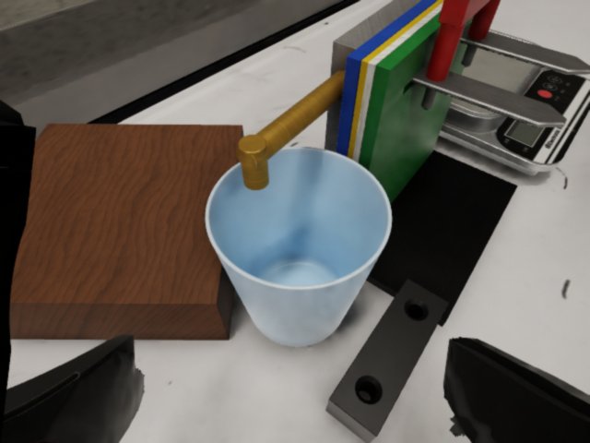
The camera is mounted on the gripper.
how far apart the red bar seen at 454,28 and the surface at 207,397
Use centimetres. about 20 cm
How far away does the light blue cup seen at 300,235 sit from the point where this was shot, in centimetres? about 21 cm
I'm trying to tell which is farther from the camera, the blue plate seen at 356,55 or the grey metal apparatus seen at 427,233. the grey metal apparatus
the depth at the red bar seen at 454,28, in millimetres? about 141 mm
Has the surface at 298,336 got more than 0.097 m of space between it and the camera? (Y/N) Y
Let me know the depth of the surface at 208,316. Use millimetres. about 177 mm
